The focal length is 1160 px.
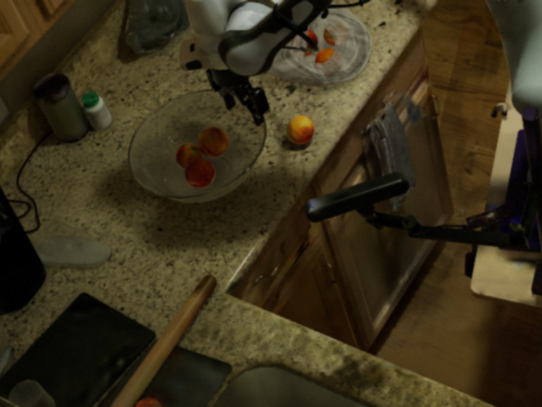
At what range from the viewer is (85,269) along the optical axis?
2.399 metres

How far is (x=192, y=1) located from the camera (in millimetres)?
2096

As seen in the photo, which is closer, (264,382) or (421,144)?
(264,382)

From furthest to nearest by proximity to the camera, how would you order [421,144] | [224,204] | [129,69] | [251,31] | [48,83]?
[421,144] → [129,69] → [48,83] → [224,204] → [251,31]

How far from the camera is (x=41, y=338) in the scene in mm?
2303

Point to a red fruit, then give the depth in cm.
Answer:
(194, 173), 239.6 cm

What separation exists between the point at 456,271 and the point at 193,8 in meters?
1.463

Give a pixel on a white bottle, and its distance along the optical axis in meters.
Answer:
(103, 116), 2.620 meters

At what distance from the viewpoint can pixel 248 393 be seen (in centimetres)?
221.5

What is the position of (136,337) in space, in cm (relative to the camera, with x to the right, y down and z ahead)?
(-25.9, 26.0, 225.0)

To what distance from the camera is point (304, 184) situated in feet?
7.932

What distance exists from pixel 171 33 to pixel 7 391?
967 mm

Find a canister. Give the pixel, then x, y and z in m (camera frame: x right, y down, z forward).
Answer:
[50, 89], at (-0.485, -0.249, 2.561)

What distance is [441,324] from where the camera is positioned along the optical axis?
125.53 inches

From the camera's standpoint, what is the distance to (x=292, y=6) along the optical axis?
196.8cm

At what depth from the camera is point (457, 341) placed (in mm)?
3143

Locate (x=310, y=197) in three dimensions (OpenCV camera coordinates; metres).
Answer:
(0.088, -0.014, 2.565)

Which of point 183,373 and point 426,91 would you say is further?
point 426,91

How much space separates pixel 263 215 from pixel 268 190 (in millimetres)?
64

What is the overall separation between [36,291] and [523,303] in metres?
0.980
